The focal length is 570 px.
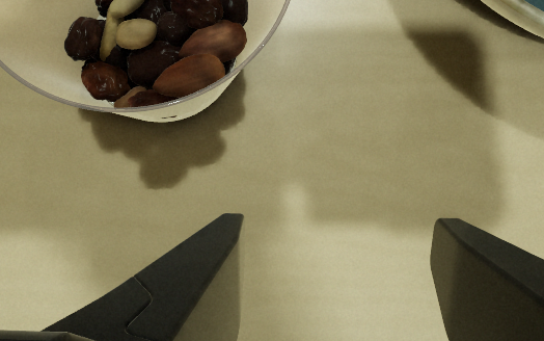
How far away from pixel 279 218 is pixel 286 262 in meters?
0.015

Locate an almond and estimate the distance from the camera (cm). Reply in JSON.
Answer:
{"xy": [214, 43], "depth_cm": 18.3}

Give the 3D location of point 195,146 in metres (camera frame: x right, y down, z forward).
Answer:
(-0.028, -0.009, 0.207)

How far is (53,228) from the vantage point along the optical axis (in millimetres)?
198

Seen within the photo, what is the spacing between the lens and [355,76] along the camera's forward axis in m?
0.215

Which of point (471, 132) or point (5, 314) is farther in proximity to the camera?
point (471, 132)

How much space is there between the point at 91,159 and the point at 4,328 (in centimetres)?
6.4

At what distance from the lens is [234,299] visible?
0.306ft

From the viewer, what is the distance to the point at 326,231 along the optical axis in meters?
0.203

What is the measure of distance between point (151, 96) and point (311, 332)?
9.6cm

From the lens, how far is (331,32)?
0.218 meters

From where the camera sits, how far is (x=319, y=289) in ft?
0.652

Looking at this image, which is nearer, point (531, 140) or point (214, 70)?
point (214, 70)

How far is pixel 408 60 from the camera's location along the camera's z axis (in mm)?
217

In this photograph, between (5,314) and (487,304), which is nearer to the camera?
(487,304)

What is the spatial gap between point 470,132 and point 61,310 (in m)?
0.159

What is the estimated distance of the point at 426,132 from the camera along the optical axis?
0.212 metres

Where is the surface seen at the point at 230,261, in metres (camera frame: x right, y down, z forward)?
(-0.006, 0.014, 0.089)
